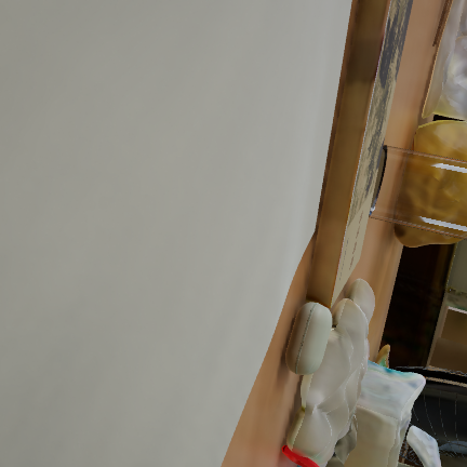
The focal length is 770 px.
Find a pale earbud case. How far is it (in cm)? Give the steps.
Location: (303, 349)
Edges: (299, 373), (319, 304)
Size in the image = √((319 − 299)² + (373 − 304)²) = 72 px
True size ≈ 5.0 cm
Distance = focal length × true size ÷ size in the image = 770 × 5.0 ÷ 72 = 53.5 cm
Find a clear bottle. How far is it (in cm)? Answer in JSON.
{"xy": [399, 191], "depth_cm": 66.6}
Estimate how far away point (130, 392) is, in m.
0.145
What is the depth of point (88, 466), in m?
0.129
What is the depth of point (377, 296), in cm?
101.0
